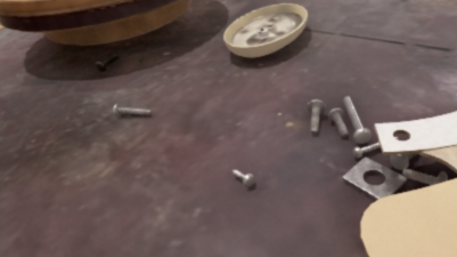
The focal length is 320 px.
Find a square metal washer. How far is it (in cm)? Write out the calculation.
Location: (378, 190)
Opposite edges: (353, 166), (396, 191)
Span in the image = √((396 - 353)² + (191 - 166)²) = 50 px
True span ≈ 2.2 cm
Distance from the camera = focal length × true span / span in the image = 320 × 2.2 / 50 = 14.1 cm
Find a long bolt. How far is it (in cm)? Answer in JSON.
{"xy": [361, 131], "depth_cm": 16.0}
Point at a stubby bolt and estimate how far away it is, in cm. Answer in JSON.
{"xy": [335, 113], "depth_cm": 17.6}
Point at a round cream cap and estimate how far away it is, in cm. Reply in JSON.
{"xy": [254, 34], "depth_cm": 26.0}
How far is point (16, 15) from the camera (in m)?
0.237
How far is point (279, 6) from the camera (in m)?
0.287
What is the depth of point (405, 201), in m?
0.110
